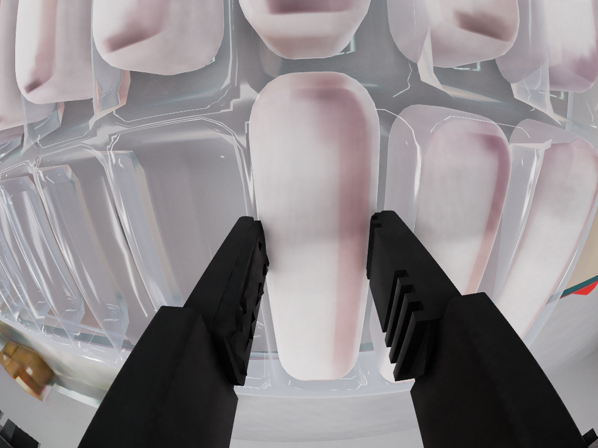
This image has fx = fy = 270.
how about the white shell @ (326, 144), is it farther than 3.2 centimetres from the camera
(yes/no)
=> Yes.
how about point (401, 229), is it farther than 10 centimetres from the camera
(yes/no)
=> No.
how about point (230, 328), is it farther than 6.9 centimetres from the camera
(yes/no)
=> No.
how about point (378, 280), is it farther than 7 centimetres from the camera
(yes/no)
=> No.
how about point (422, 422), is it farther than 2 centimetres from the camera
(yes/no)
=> Yes.
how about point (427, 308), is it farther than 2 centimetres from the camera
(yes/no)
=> Yes.
